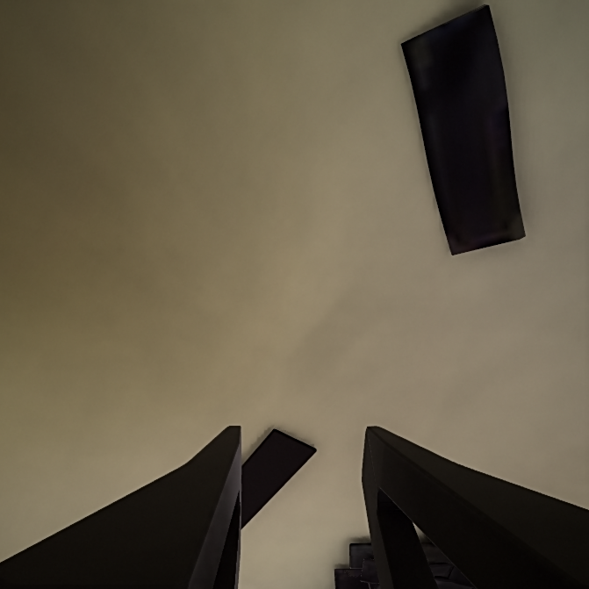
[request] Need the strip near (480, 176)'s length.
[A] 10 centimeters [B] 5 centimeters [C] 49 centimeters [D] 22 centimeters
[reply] [B]
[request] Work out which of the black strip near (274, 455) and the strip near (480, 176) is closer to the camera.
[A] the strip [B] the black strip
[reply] [A]
